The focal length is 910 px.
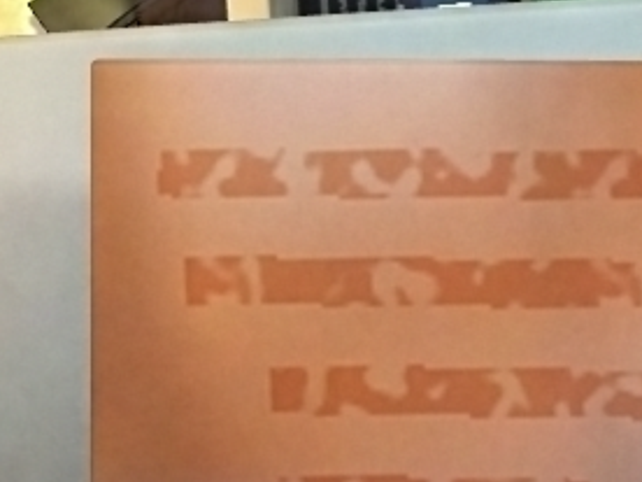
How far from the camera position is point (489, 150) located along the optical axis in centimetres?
9.2

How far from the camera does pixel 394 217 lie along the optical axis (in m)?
0.094

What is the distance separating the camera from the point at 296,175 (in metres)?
0.095

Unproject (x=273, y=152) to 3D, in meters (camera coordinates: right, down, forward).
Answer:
(-0.005, -0.009, 0.096)

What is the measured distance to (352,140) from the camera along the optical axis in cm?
9.4

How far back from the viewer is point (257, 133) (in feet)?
0.314

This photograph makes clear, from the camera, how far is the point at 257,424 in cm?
9.7

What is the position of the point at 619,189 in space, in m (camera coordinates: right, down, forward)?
(0.031, -0.005, 0.090)

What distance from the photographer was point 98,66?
0.322ft

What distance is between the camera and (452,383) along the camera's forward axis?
0.307 feet

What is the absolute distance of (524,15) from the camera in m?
0.193

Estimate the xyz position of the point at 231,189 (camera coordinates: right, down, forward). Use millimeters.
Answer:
(-9, -5, 96)
